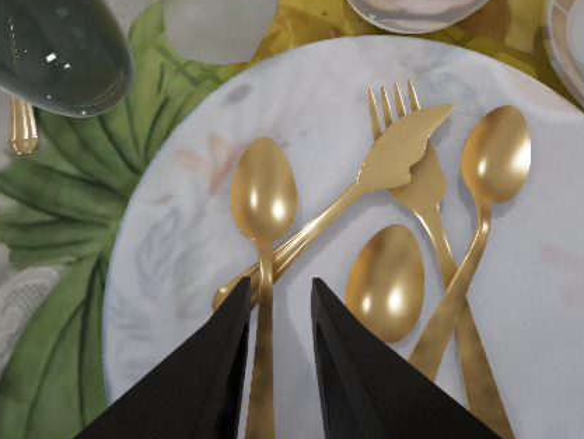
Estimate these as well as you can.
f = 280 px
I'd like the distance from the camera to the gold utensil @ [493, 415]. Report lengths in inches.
5.3 in
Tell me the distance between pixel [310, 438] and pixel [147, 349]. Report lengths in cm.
8.2 cm
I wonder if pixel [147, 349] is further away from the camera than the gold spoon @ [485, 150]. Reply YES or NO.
NO
